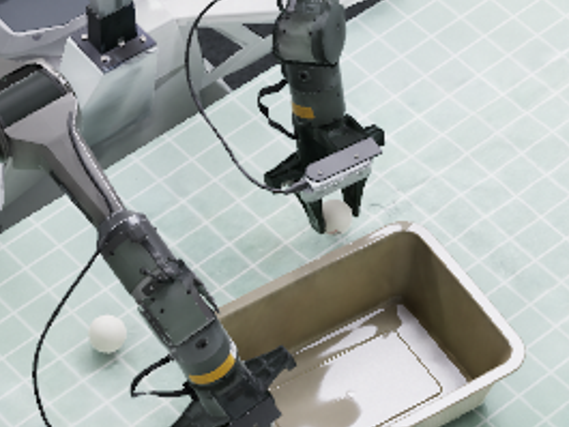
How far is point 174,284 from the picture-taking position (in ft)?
8.575

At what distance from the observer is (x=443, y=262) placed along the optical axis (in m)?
2.935

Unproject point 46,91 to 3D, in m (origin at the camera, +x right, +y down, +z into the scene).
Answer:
(-0.230, -0.118, 2.688)

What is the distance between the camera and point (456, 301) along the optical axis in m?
2.932

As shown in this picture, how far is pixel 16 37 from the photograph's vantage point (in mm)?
3231

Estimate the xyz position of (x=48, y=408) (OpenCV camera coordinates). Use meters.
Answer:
(-0.249, 0.206, 2.918)

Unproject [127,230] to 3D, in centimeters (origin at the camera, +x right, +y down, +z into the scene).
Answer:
(-14.8, 1.6, 261.7)

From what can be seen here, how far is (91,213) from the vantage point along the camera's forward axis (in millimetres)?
2644

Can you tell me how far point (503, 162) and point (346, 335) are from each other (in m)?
0.306

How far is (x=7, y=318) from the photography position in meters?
2.992

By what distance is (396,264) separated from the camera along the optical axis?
2.987m

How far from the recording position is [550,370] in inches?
116.52

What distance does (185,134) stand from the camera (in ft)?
10.372

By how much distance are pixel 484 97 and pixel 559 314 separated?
0.319 meters
